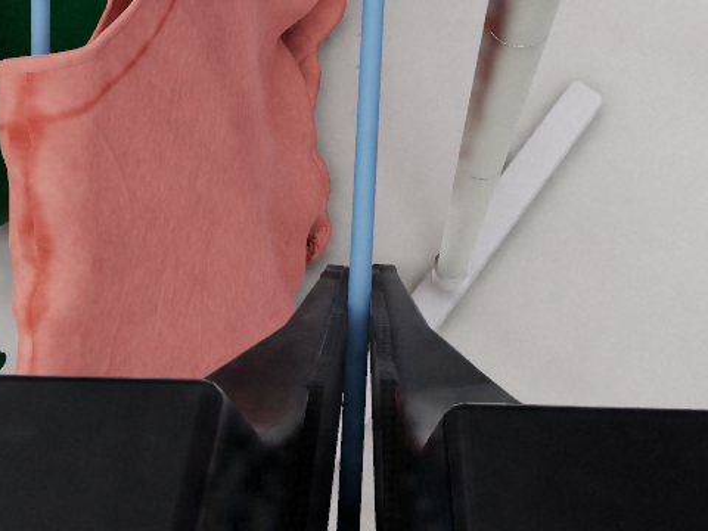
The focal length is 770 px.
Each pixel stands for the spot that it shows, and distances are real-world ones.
Going straight from point (375, 74) to point (471, 337) covers 416 mm.
In camera coordinates, point (471, 337) has a depth of 533 mm.
The direct distance between point (425, 230) and point (347, 49) works out to 155 mm.
The estimated depth of point (71, 106) from the camera is 176 mm.
By my estimate, point (347, 49) is 588 mm from the camera.
Point (375, 74) has a depth from the camera of 133 mm.
Point (227, 241) has a depth from the camera of 314 mm.
From the viewpoint of this photo, point (425, 230) is 552 mm away.
